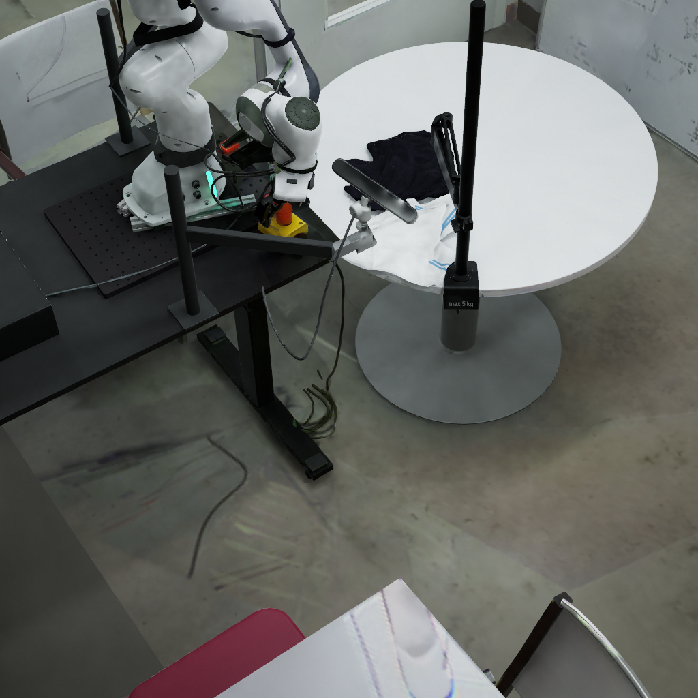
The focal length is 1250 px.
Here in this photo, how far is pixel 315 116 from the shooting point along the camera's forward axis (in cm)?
232.6

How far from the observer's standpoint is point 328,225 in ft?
9.514

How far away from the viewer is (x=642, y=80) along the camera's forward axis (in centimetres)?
411.8

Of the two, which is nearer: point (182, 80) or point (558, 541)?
point (182, 80)

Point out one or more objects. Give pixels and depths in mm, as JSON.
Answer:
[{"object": "black stand", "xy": [465, 285], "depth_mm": 2761}]

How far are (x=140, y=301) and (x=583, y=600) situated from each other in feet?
4.330

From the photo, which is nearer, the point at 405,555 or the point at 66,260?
the point at 66,260

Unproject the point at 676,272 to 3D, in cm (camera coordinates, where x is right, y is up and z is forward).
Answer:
(98.4, 23.0, 375.7)

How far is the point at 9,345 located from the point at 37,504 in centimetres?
90.9

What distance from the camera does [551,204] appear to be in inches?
115.40

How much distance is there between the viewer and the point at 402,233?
9.342 ft

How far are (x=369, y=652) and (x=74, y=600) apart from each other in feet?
3.711

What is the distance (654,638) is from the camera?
117.42 inches

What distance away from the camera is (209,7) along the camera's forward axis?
2.220 m

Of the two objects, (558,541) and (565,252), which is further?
(558,541)

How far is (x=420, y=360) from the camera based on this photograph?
3.533 m

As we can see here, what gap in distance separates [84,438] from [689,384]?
1672 mm

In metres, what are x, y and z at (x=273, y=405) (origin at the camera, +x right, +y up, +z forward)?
(-0.203, -0.154, 3.377)
